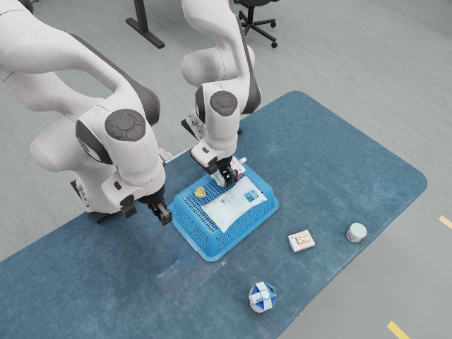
Before I pick it up, is the pale pink box wider than 10 cm? Yes or no?
=> No.
How far is the blue basket seen at (210, 250) located from the pale pink box seen at (295, 247) (cm)?
=> 28.0
